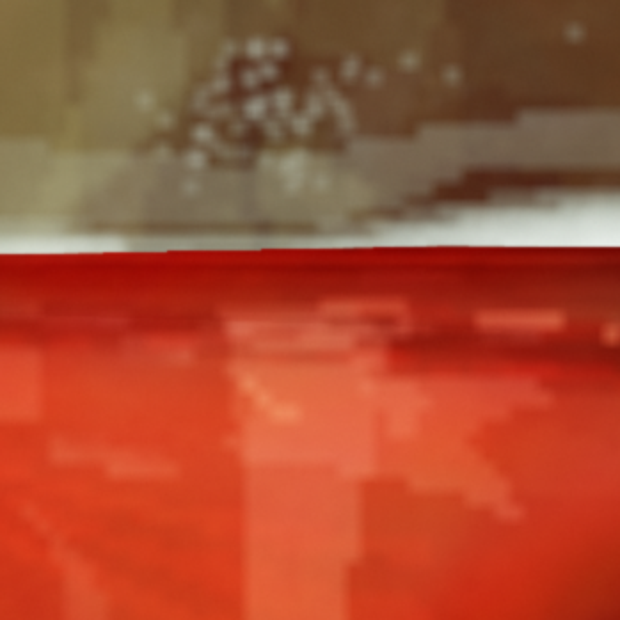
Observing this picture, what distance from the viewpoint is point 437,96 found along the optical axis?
6.05 inches

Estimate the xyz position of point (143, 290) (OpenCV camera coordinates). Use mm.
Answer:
(-3, 0, 29)

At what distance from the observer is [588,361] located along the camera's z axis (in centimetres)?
2.6

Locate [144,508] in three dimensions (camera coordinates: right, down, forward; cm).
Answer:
(-0.3, 0.4, 3.2)

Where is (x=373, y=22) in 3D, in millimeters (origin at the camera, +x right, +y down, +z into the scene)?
(6, -27, 153)

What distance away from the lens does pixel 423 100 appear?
0.504 ft

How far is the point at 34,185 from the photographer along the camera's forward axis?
6.10 inches

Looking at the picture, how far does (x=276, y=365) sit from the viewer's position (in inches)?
1.13

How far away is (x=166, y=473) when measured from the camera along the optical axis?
1.22 inches

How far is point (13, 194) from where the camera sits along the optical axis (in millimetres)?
155

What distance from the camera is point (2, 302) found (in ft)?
0.10

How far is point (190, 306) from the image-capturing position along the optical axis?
2.9 centimetres
